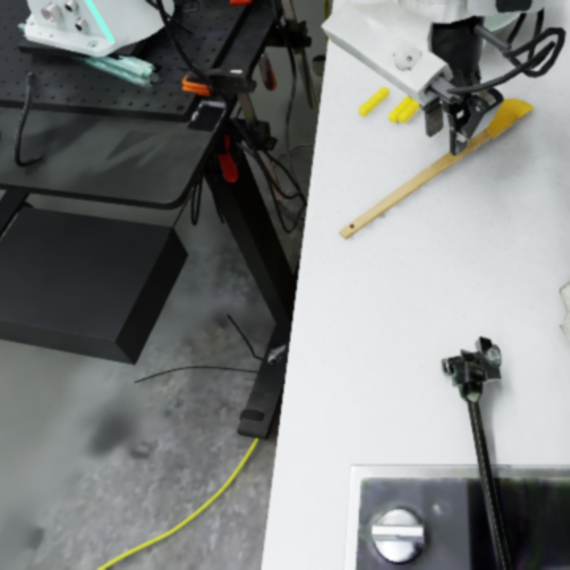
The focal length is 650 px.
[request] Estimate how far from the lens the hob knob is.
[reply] 50.6 centimeters.
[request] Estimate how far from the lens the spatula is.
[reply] 77.2 centimeters.
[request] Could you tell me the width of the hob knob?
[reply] 4.2 centimeters.
